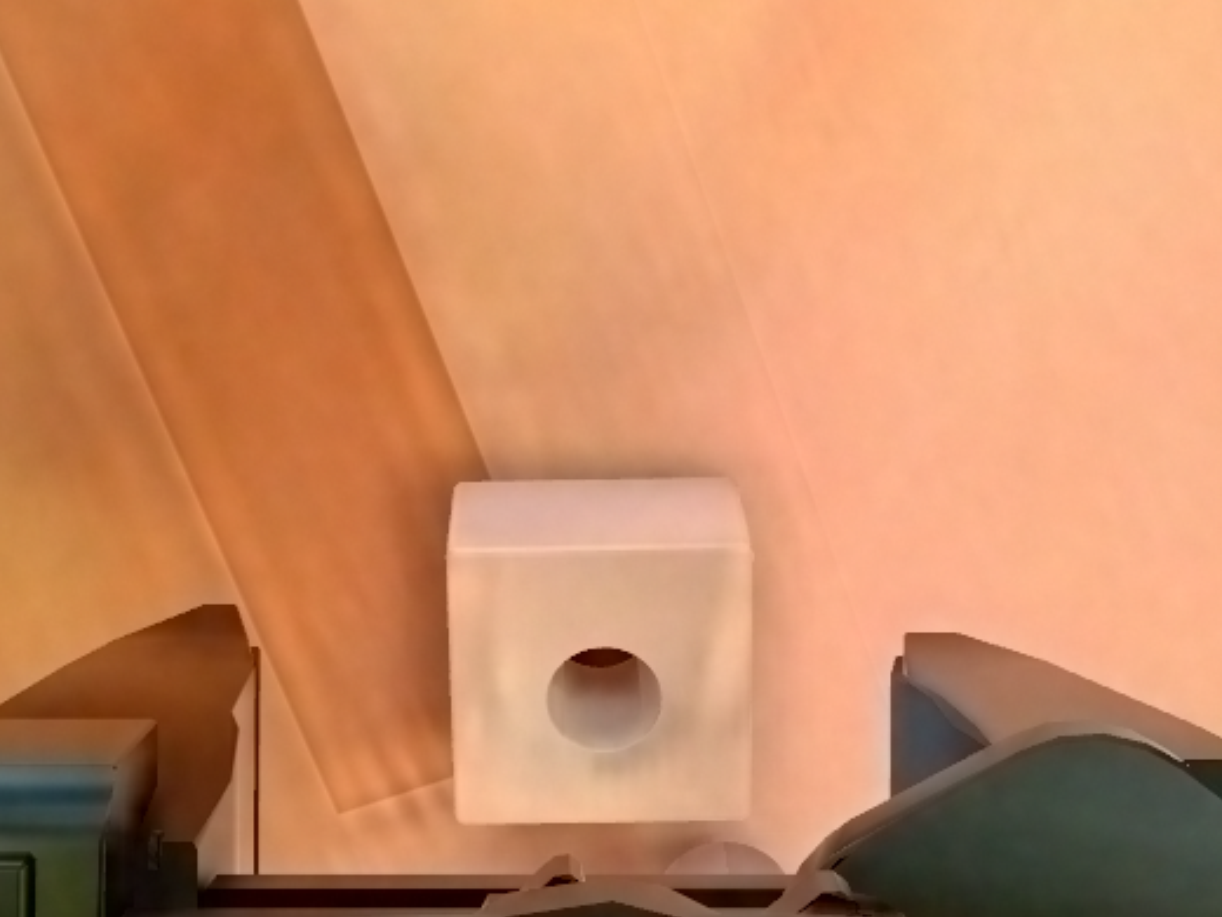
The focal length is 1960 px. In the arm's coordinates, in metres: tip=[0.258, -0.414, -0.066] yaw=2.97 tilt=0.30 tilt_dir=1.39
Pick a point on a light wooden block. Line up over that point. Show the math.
Light wooden block: at (525, 723)
Spot straight below the gripper: (572, 600)
Offset right in the image ~ -0.005 m
Offset up in the image ~ -0.013 m
Image right, in the arm's axes = (cos(yaw), sin(yaw)) = (cos(2.97), sin(2.97)) = (-0.985, 0.171)
Image up, in the arm's axes = (-sin(yaw), cos(yaw)) = (-0.171, -0.985)
Move = offset right * image right + offset up * image up = -0.005 * (-0.985, 0.171) + (-0.013) * (-0.171, -0.985) = (0.007, 0.012) m
Goal = tip + move = (0.258, -0.414) + (0.007, 0.012) = (0.265, -0.402) m
Distance to move = sqrt(0.007**2 + 0.012**2) = 0.014 m
Lined up before the move (within 0.02 m)? 0.014 < 0.02, so yes
